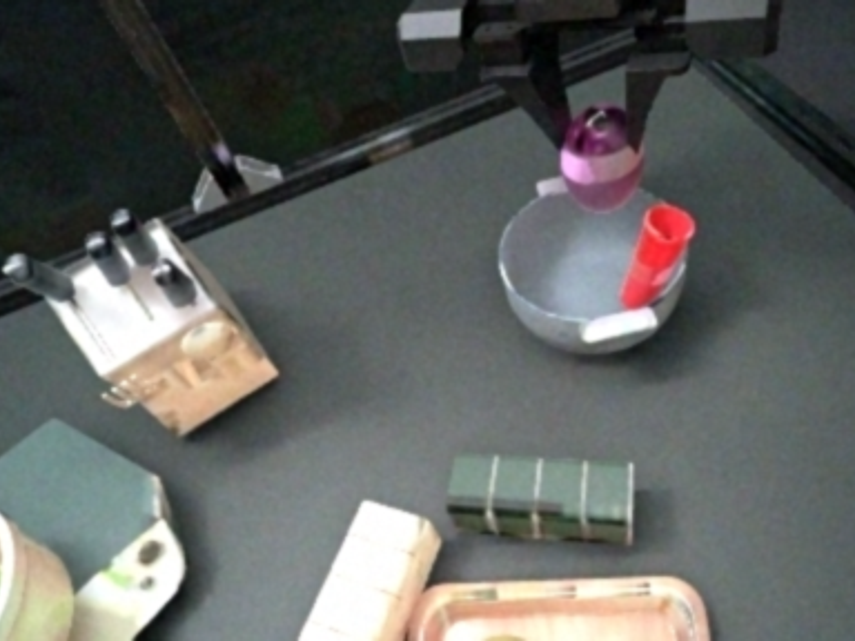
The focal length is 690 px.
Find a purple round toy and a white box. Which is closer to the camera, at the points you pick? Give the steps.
Purple round toy: at (606, 181), depth ≈ 39.5 cm
White box: at (359, 608), depth ≈ 34.5 cm
Compare the depths: 34.5 < 39.5
Closer to the camera: white box
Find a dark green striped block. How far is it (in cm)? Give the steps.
Pixel: (575, 486)
Edges: (447, 493), (632, 504)
Size in the image = √((632 − 447)² + (504 − 493)²) = 185 px
Actual size ≈ 9.7 cm
Distance from the camera = focal length × actual size ÷ size in the image = 690 × 9.7 ÷ 185 = 36.2 cm
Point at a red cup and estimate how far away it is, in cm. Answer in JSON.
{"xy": [664, 228], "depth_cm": 42.1}
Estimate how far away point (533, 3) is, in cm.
32.4
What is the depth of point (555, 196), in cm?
47.8
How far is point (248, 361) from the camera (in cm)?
45.6
